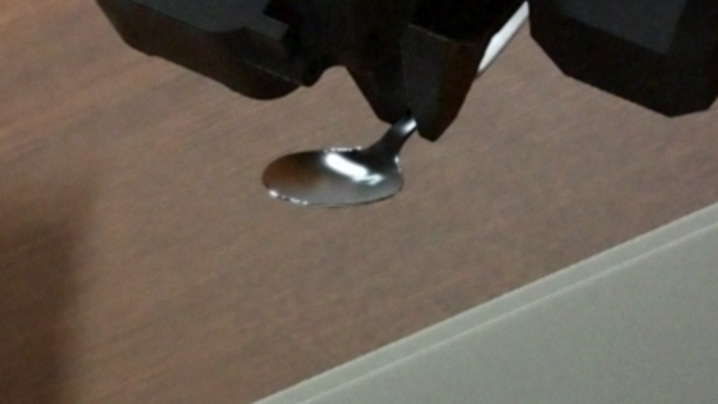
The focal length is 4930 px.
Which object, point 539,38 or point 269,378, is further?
point 269,378

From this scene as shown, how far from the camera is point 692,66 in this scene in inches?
39.27

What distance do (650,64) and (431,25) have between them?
0.06m

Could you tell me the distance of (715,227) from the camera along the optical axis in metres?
0.68

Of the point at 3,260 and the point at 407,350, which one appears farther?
the point at 3,260

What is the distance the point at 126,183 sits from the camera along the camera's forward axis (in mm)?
1211

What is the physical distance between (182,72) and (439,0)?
7.93 inches

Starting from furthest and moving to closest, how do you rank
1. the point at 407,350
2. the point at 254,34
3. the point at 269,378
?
1. the point at 269,378
2. the point at 254,34
3. the point at 407,350

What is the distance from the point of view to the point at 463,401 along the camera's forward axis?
0.66 metres

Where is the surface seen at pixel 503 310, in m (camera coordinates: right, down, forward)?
(0.020, 0.015, 0.687)

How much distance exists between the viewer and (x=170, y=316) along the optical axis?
1182 mm

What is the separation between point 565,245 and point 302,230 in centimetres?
6.4

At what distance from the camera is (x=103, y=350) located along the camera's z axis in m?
1.18

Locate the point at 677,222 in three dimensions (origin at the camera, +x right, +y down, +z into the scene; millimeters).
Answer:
(45, 3, 695)

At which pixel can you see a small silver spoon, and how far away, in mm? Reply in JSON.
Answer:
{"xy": [355, 169], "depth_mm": 1104}

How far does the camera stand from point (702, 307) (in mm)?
671

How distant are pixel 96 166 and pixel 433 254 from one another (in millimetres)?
89

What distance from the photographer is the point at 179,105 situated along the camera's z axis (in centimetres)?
122.6
